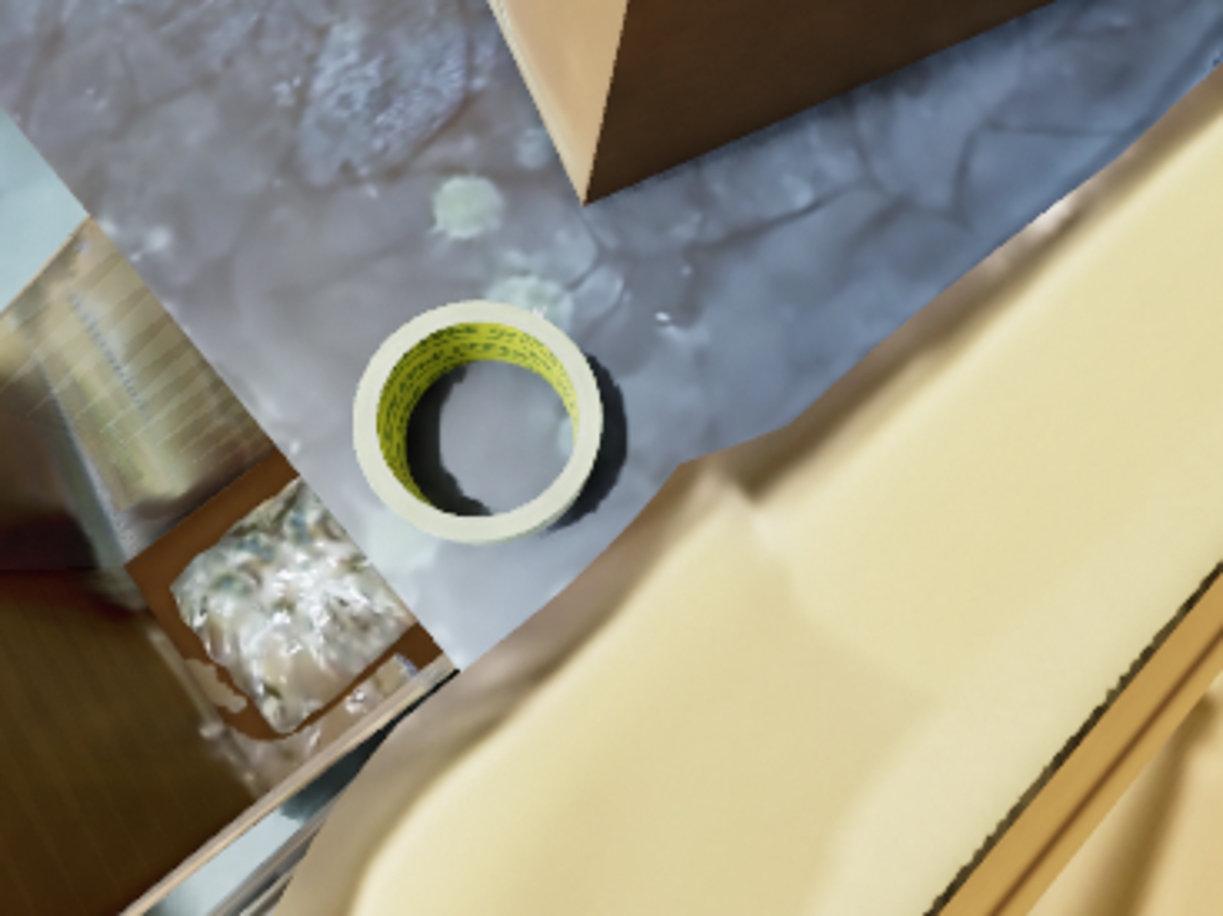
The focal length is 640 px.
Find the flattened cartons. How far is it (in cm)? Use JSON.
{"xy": [924, 517], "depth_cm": 12.6}
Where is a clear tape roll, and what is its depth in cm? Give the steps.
Location: (378, 411)
Edge pixels: (356, 402), (599, 442)
Apparent span = sqrt((599 - 356)**2 + (442 - 402)**2) = 246 px
Physical span ~ 9.3 cm
Depth = focal length * physical span / apparent span = 640 * 9.3 / 246 = 24.2 cm
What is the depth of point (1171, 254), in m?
0.139
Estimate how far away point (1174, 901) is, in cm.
8.7
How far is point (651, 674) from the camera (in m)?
0.119
